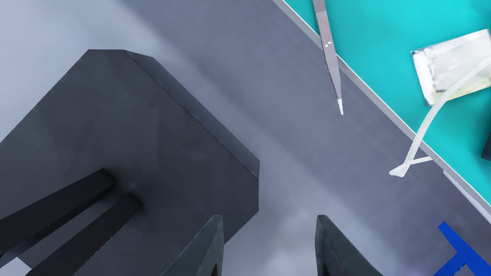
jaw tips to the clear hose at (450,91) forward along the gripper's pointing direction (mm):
155
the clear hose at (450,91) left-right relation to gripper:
right
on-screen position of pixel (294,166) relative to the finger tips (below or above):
above
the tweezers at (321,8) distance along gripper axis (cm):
19.5
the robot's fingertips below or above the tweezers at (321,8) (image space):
below
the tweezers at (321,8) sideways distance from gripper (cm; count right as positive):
4.6
